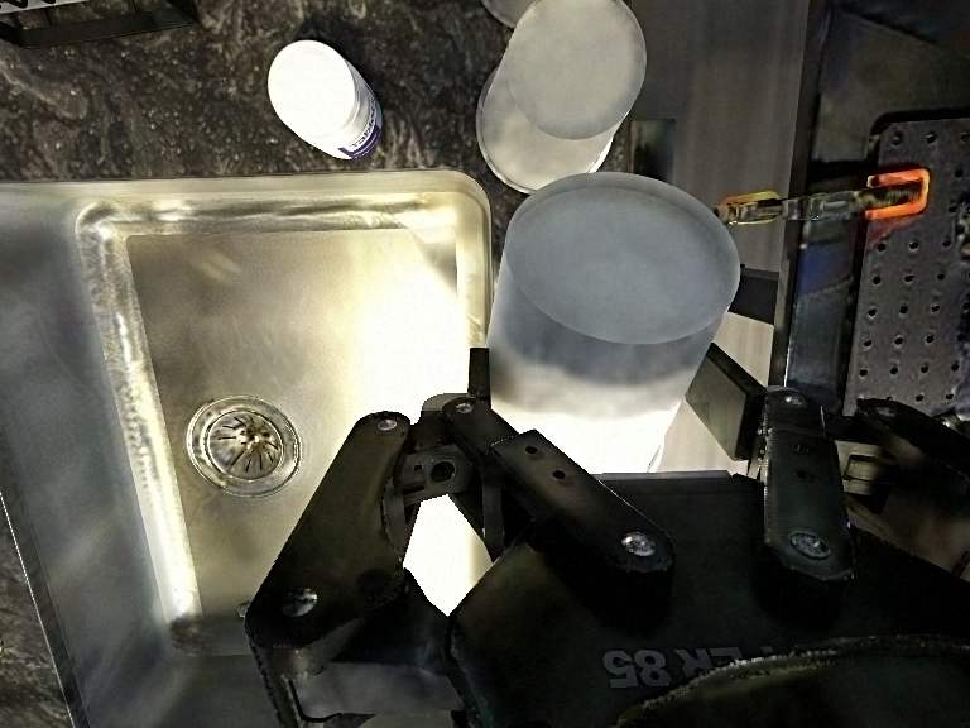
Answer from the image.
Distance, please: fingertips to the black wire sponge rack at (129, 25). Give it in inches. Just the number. 13.6
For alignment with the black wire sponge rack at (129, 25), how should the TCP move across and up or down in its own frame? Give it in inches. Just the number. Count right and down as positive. -9.8, -5.2
